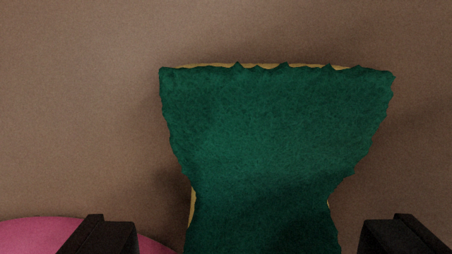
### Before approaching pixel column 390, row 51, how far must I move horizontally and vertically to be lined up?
Slide 5.8 cm right and 5.6 cm up.

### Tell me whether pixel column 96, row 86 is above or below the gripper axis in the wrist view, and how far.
Go 4.2 cm up.

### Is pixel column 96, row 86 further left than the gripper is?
Yes

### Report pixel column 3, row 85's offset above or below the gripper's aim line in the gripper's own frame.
A correction of 4.3 cm up.

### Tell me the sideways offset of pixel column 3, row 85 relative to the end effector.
10.2 cm left or so.

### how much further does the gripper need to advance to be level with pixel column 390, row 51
About 2.8 cm, forward only.

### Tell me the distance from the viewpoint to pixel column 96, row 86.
About 9.9 cm from the camera.

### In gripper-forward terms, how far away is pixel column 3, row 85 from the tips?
I'd say 3.1 cm.

